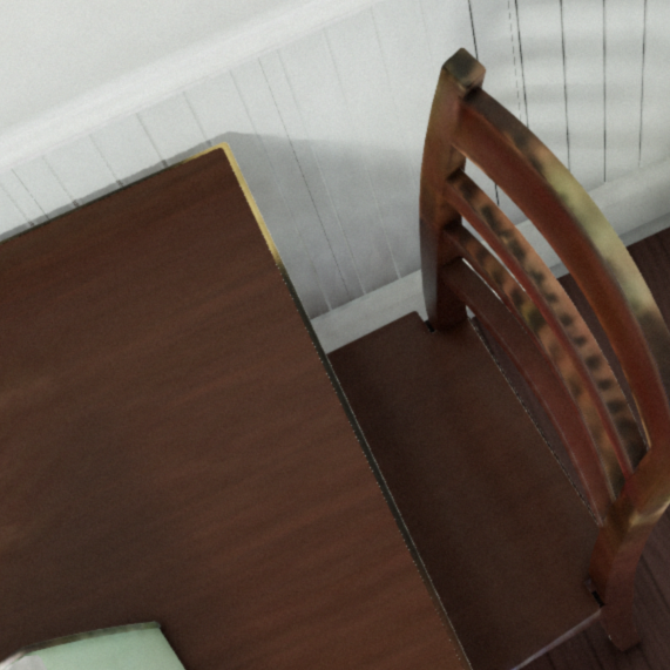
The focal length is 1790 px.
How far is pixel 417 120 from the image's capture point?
2.024 metres

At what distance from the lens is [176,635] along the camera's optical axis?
1.687 meters

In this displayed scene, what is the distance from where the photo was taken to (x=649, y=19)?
2.039 m

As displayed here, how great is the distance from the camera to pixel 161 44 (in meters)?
1.683

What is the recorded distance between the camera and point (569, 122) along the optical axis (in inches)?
86.38

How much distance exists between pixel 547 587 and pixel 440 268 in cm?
37.0

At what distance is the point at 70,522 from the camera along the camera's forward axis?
5.707ft

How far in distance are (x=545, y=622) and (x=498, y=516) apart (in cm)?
12.8

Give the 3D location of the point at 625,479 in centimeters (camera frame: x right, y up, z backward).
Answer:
(26.9, -13.4, -166.0)

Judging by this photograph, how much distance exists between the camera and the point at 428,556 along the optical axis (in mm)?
1995

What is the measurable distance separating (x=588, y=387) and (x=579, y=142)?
2.104ft

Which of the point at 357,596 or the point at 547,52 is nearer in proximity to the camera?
the point at 357,596

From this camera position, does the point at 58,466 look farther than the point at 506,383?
No

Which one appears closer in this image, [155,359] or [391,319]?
[155,359]

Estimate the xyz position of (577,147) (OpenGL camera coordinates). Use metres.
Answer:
(0.307, 0.237, -2.268)

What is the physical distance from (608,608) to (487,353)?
0.318 meters

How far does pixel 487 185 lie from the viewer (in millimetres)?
2259
